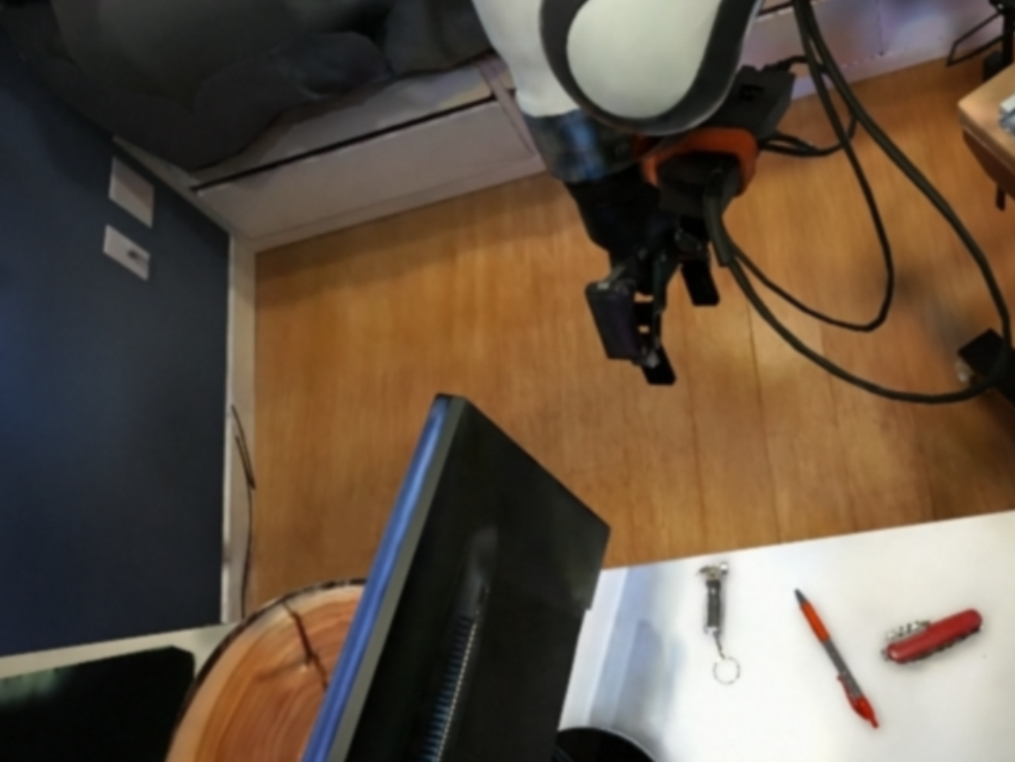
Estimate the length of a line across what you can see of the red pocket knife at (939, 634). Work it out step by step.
Actual span ≈ 9.5 cm
Opposite edges: (881, 654), (982, 620)
Span in the image = sqrt((982 - 881)^2 + (654 - 620)^2) = 107 px
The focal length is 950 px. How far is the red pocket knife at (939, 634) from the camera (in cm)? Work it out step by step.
Depth = focal length * actual span / span in the image = 950 * 9.5 / 107 = 84.3 cm
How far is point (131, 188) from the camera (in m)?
2.039
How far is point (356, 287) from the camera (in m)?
2.275
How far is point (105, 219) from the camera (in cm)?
194.1
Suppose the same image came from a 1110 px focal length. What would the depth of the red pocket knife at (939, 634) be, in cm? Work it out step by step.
Depth = focal length * actual span / span in the image = 1110 * 9.5 / 107 = 98.6 cm
